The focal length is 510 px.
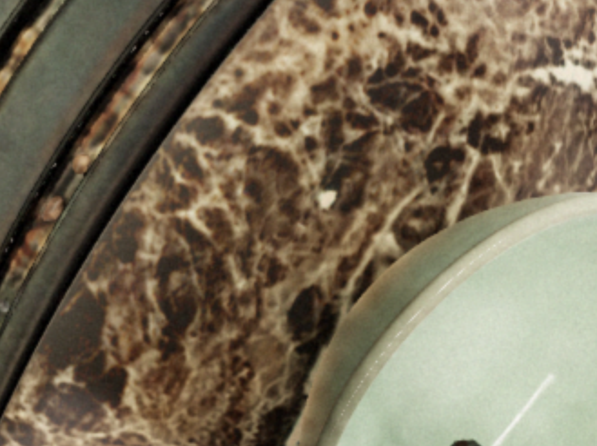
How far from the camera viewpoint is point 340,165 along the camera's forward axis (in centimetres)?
13.0

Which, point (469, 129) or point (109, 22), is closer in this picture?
point (109, 22)

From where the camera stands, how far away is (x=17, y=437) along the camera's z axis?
0.124 m

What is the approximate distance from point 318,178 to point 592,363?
0.331 ft

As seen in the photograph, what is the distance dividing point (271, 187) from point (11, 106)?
69 millimetres

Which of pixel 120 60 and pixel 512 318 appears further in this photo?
pixel 512 318

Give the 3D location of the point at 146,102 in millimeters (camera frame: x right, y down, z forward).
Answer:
(-37, -29, 116)

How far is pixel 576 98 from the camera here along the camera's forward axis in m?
0.143

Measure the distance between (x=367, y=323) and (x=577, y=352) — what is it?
0.317 ft

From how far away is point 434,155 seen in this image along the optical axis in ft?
0.445

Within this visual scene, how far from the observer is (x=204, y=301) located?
0.129 m

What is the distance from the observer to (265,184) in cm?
12.7

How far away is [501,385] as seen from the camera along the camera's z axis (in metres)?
0.146

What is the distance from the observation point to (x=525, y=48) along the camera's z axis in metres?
0.135

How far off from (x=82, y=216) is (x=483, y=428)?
0.442 feet

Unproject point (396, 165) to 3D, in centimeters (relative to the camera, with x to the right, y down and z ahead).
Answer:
(2.6, -1.5, 13.4)

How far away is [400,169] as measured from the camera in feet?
0.440

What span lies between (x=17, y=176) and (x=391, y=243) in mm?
100

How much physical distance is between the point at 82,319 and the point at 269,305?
0.050 m

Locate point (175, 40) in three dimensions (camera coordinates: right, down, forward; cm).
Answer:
(-3.2, -4.7, 12.3)
